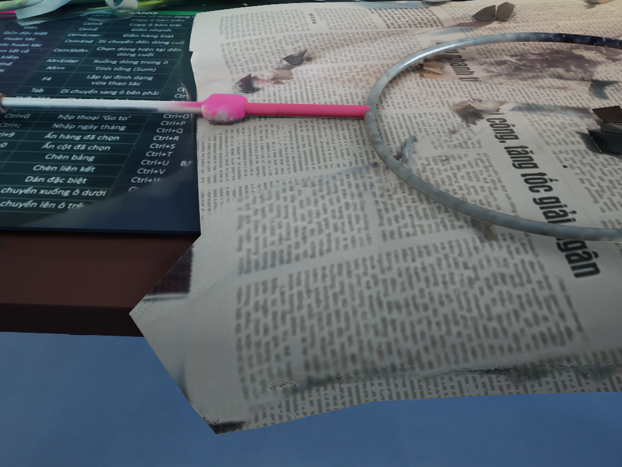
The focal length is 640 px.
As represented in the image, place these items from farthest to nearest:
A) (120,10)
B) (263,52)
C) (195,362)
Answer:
(120,10), (263,52), (195,362)

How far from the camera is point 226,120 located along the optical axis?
0.410 m

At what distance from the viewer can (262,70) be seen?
1.512ft

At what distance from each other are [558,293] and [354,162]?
0.135 m

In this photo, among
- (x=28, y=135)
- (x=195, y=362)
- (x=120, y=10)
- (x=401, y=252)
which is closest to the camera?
(x=195, y=362)

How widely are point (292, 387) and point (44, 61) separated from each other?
0.368 m

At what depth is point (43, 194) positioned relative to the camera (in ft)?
1.266

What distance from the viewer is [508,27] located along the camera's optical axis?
52.1 centimetres

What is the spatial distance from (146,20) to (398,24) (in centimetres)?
22.7

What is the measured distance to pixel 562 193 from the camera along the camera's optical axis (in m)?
0.361

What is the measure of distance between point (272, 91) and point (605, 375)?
0.889 ft

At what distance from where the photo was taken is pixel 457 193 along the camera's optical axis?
1.181 feet

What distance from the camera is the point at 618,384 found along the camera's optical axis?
293mm

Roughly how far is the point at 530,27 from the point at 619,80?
9.4cm

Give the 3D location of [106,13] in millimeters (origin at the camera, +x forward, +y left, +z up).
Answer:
(598, 191, 205)

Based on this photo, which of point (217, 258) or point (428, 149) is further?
point (428, 149)

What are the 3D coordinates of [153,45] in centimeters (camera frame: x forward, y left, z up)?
(53.6, 13.2, 15.7)

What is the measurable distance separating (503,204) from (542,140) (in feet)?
0.234

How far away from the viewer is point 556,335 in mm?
307

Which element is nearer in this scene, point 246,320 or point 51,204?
point 246,320

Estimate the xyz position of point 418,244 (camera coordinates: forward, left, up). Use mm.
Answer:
(338, -57, -6)

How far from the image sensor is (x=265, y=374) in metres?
0.302

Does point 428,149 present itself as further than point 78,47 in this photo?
No
